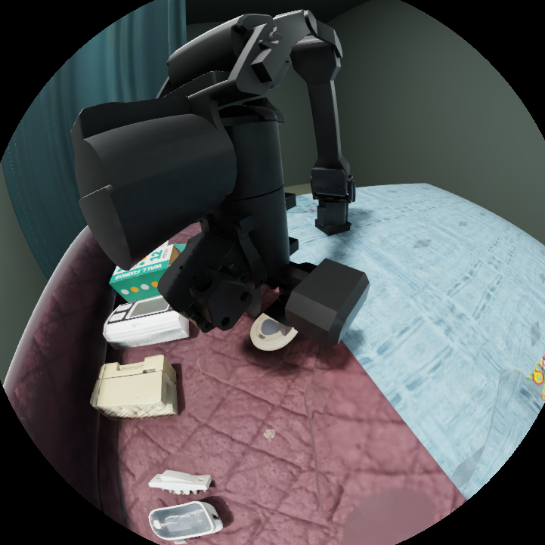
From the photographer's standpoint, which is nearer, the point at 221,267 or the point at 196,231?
the point at 221,267

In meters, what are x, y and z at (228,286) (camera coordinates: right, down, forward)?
(-0.023, 0.007, 0.104)

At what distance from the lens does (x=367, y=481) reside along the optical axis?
0.315 feet

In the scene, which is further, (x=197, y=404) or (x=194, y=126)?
(x=197, y=404)

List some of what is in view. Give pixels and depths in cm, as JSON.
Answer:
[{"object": "beige rectangular block", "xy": [153, 388], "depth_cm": 16.1}, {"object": "small rectangular plate", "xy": [179, 481], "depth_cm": 9.8}, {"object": "white blood pressure monitor", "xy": [168, 326], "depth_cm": 22.8}]

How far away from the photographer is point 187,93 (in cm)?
6.8

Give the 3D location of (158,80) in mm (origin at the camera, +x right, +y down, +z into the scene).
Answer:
(-473, -780, 479)

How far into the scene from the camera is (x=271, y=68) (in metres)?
0.062

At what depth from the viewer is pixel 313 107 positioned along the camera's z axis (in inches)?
10.16

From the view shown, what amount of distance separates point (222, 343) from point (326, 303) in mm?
179

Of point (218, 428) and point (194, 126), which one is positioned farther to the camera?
point (218, 428)

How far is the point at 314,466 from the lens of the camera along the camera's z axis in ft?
0.394

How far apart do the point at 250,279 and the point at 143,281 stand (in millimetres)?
224

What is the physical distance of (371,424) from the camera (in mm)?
142

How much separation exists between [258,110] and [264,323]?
219mm

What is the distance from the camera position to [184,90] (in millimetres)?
67

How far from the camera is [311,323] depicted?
12.2cm

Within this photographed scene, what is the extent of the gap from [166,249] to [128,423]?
0.269 m
